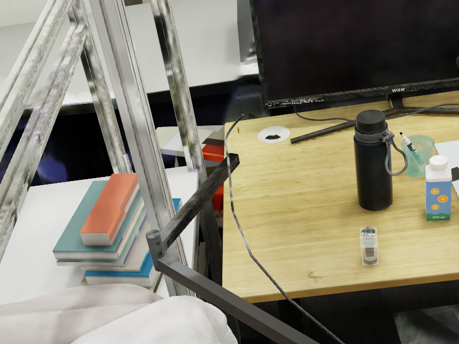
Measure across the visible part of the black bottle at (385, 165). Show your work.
Actual size ≈ 12.0 cm
Edges: (355, 168), (407, 164)
Size in pixels = √((407 − 355)² + (168 − 164)²) = 52 px
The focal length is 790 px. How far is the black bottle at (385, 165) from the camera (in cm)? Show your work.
Distance = focal length × actual size ÷ size in pixels = 790 × 12.0 ÷ 52 = 182.3 cm
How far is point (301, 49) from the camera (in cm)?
211.6
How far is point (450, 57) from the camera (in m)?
2.095
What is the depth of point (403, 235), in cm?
176.5
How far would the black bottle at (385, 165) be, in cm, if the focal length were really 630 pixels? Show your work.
Distance = focal length × actual size ÷ size in pixels = 630 × 12.0 ÷ 52 = 145.4 cm
